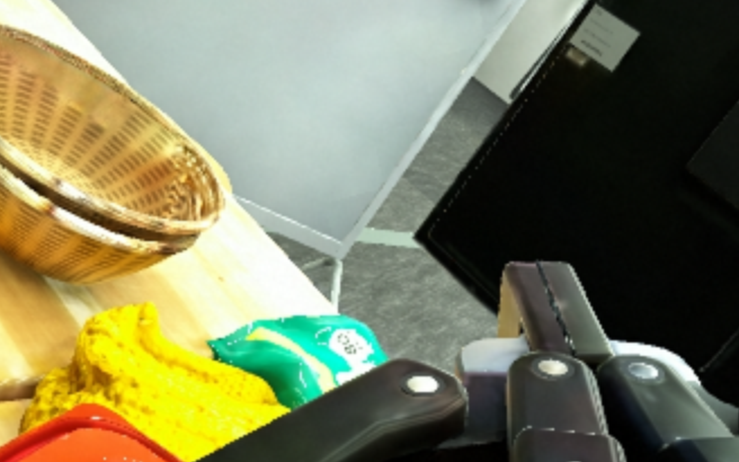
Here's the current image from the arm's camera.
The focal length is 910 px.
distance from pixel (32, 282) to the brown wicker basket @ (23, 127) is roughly 13.7 cm
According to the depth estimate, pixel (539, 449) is 9.9 cm from the camera.
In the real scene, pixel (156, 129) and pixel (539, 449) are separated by 61.7 cm, point to point.
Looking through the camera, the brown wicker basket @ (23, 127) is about 65.5 cm away.
